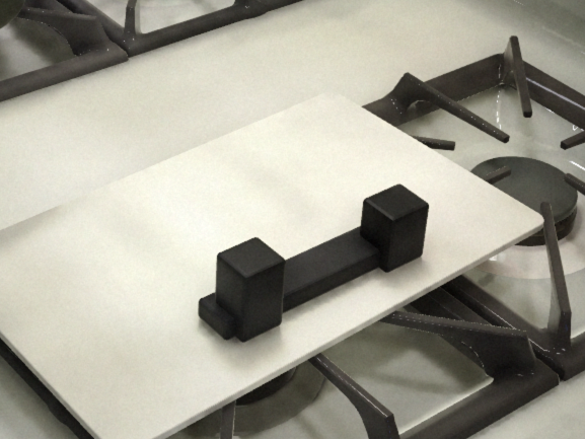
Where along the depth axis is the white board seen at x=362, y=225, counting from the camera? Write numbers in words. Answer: Seven hundred seventy-six millimetres.
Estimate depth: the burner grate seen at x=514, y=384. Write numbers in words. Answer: Seven hundred fifty-two millimetres.
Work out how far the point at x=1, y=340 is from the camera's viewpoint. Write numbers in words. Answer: Seven hundred fifty-six millimetres.
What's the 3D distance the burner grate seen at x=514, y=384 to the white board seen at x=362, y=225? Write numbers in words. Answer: One hundred fifteen millimetres.
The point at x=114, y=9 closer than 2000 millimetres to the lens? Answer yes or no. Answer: Yes.
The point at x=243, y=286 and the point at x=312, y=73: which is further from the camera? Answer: The point at x=312, y=73.
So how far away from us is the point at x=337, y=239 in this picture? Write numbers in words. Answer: Seven hundred seventy-six millimetres.
